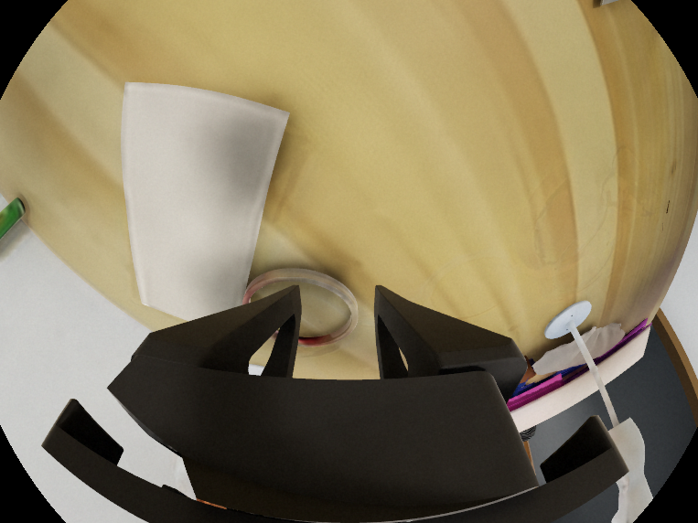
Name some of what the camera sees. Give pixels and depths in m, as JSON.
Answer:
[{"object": "white paper sheet", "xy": [189, 222], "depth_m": 0.132}, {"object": "thin ring", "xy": [333, 286], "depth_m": 0.157}]

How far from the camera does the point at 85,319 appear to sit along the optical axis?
6.28 inches

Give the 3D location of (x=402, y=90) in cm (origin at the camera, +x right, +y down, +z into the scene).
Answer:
(2.2, -7.0, 9.2)

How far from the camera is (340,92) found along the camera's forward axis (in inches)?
3.67

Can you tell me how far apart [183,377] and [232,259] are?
12.4 cm

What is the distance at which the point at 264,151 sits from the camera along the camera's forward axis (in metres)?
0.107

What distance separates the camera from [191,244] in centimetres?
14.2

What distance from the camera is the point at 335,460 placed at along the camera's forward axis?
2.7 centimetres

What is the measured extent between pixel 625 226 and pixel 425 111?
201 millimetres

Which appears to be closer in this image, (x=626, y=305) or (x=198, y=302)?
(x=198, y=302)

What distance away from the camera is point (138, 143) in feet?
0.318

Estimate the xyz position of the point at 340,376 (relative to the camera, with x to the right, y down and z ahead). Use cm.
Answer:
(-0.9, 12.1, 26.3)

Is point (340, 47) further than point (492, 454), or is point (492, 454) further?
point (340, 47)

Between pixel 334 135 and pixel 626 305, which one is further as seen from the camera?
pixel 626 305

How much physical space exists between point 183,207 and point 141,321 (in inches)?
6.65

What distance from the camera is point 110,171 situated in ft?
0.345

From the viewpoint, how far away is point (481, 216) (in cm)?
13.3

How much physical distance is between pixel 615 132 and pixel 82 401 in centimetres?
44.0
